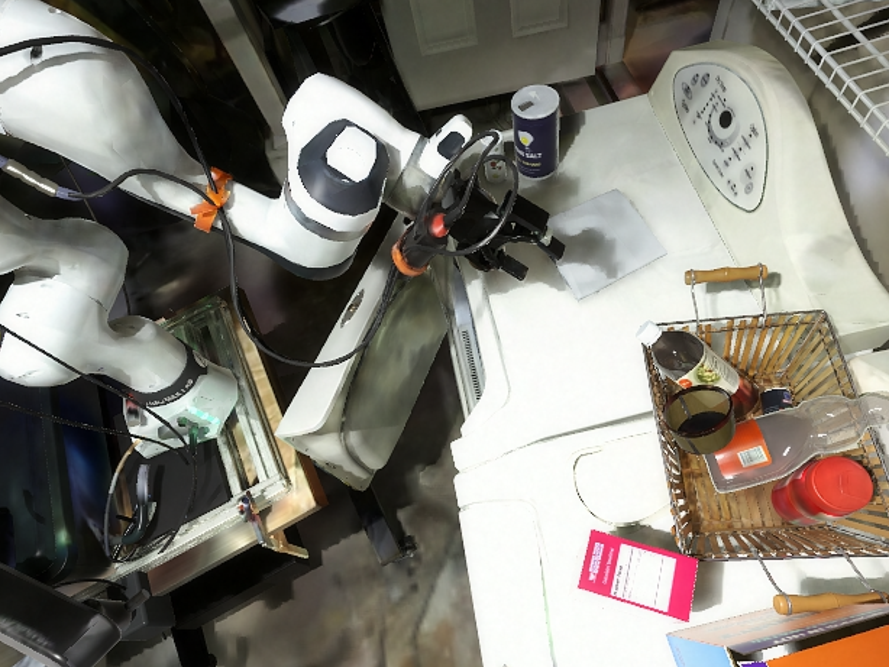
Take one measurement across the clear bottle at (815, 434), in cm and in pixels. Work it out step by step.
Physical size ≈ 7.1 cm
Edges: (804, 400), (822, 455)
Size in the image = √((822 − 804)² + (455 − 400)²) = 58 px
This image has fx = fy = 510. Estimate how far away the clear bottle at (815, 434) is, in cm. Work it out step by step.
Depth = focal length × physical size / size in the image = 510 × 7.1 / 58 = 62.4 cm
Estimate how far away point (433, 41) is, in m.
1.966
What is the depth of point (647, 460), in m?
0.737
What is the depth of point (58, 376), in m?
0.682
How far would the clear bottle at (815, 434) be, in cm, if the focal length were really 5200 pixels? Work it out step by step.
Depth = focal length × physical size / size in the image = 5200 × 7.1 / 58 = 636.6 cm
